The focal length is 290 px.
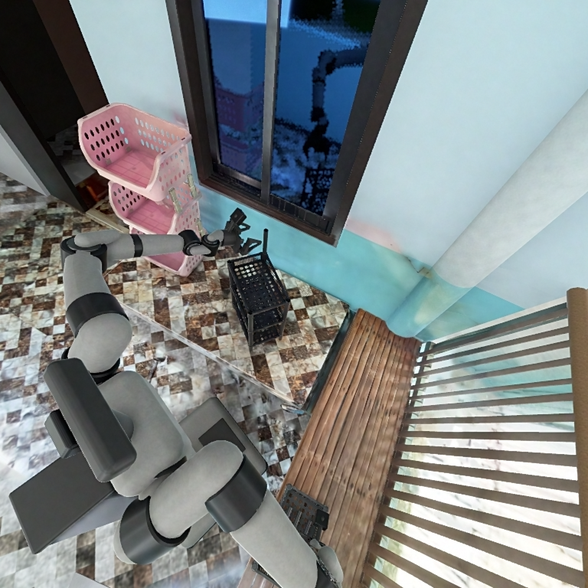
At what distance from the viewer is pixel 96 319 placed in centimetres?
49.5

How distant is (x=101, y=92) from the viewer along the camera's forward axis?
48.93 inches

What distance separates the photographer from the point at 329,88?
84.2 cm

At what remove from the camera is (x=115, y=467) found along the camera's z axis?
1.116ft

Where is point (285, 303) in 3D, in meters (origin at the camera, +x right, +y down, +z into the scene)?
(-0.030, 0.035, 1.062)

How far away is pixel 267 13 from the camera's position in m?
0.767

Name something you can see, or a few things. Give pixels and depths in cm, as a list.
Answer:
- black plastic crate (322, 507): 102.2 cm
- pink basket (146, 162): 116.8 cm

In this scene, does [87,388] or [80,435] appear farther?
[87,388]

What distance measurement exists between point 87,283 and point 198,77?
895 millimetres

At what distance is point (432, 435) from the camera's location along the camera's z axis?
1.054 meters

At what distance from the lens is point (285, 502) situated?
1.042 meters

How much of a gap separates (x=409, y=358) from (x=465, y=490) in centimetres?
63.0

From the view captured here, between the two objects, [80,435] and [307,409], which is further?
[307,409]

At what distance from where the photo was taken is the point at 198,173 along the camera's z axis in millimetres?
1323

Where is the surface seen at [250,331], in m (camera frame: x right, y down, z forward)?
(-0.171, 0.147, 1.135)

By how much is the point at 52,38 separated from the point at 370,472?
84.24 inches

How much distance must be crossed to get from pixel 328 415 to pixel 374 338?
448 millimetres

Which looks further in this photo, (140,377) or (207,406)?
(207,406)
